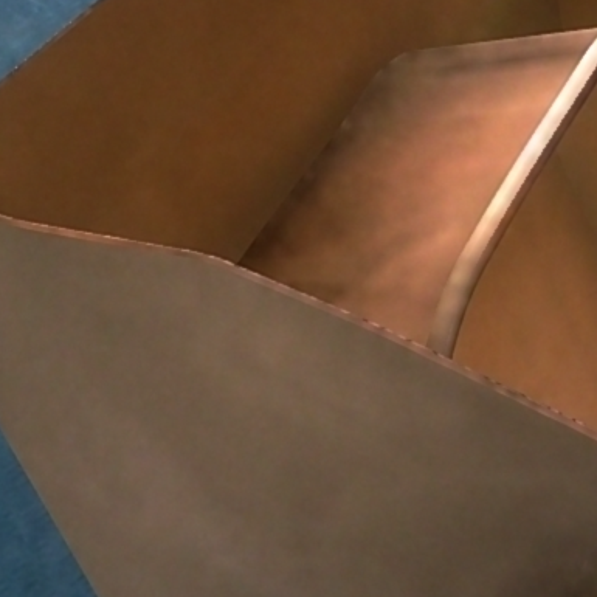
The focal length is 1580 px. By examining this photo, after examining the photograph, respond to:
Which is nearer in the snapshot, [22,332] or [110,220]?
[22,332]

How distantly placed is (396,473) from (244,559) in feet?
0.156

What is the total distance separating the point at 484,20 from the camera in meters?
0.361

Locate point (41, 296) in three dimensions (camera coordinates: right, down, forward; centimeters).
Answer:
(-3.4, 0.0, 20.9)

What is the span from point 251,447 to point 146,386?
0.018m

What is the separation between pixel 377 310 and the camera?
0.247 metres

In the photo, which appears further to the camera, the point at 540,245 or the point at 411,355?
the point at 540,245

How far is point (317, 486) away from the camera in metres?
0.195

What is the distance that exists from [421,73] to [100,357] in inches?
4.20

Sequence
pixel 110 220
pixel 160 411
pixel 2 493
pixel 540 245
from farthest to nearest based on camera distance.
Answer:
pixel 2 493
pixel 540 245
pixel 110 220
pixel 160 411

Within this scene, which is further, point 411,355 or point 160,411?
point 160,411

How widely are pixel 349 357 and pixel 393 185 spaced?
0.093m

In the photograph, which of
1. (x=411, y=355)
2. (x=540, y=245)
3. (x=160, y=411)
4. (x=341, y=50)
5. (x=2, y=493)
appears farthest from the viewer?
(x=2, y=493)

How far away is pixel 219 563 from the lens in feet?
0.782

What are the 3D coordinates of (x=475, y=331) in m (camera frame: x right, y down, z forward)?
(0.035, 0.006, 0.311)

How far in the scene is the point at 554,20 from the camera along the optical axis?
0.426 meters

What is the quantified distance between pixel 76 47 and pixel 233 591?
0.287 ft

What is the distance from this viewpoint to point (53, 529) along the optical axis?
0.473 metres

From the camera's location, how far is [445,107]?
10.93 inches

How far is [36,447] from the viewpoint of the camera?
0.824ft

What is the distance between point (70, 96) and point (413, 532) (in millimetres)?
88

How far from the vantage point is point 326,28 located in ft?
0.925

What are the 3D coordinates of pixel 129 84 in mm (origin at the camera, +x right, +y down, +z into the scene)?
(-27, -34, 247)
